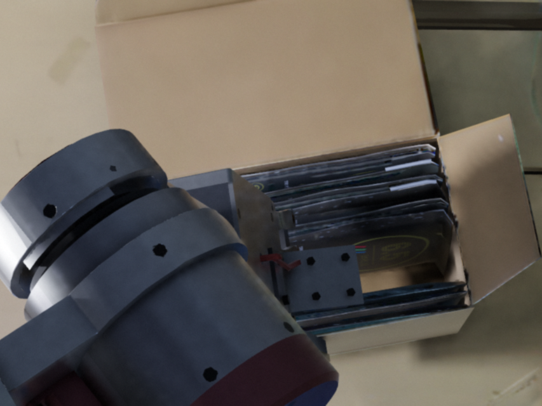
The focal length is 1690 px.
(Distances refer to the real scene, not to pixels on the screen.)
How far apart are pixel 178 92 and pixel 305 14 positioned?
81mm

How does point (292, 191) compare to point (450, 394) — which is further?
point (450, 394)

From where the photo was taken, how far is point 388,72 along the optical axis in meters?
0.903

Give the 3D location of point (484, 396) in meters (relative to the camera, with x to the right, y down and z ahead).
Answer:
(0.120, 0.109, 0.955)

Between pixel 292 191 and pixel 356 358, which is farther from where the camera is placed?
pixel 356 358

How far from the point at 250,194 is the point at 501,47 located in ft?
1.068

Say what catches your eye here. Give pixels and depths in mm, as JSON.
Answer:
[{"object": "packet", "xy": [409, 303], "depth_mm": 875}]

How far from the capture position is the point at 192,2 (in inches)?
35.95

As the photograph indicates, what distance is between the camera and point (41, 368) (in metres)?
0.495

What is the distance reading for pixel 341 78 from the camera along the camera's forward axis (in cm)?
90.2

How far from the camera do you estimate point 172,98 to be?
901 mm

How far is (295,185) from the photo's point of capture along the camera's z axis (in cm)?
90.7

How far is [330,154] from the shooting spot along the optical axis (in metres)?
0.891

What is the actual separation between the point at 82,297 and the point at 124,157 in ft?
0.164

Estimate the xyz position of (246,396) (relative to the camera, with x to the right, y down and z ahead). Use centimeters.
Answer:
(-0.7, 5.6, 49.3)

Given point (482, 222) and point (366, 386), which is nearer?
point (482, 222)

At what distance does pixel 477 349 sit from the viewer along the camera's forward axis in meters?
0.961

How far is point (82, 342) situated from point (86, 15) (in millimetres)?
537
